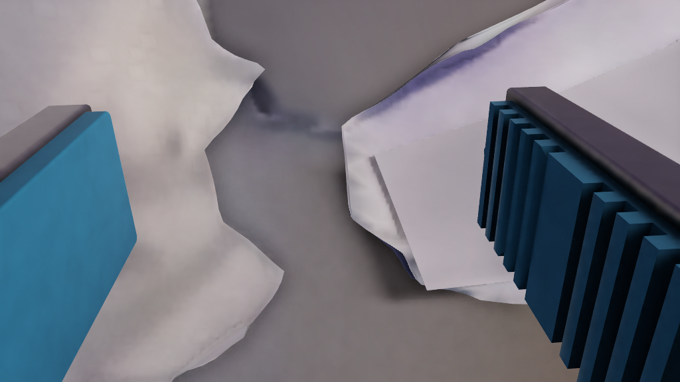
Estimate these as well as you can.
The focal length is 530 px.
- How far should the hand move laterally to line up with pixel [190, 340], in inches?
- Left by 2 inches.
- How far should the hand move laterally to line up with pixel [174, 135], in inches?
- Left by 2 inches.
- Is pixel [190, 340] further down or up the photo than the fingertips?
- Down.
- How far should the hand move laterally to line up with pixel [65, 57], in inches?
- Left by 3 inches.
